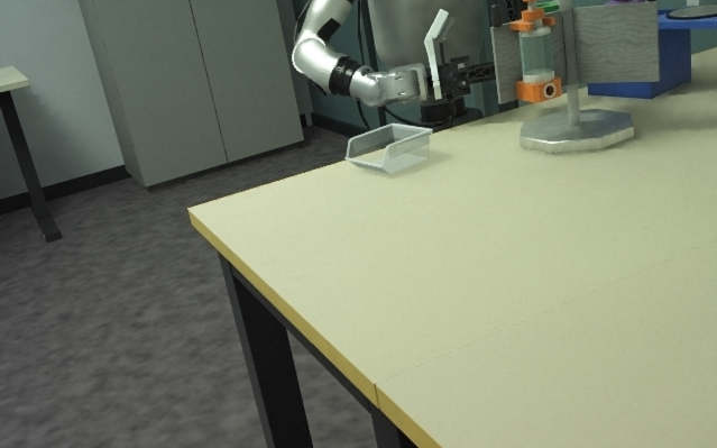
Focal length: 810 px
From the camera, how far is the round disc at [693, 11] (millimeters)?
1229 mm
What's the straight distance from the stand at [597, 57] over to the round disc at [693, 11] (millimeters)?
242 mm
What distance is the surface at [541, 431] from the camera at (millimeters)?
556 mm
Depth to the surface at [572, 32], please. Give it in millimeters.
1106 mm
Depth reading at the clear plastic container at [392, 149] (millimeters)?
1133 mm
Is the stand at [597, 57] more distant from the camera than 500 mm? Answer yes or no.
yes
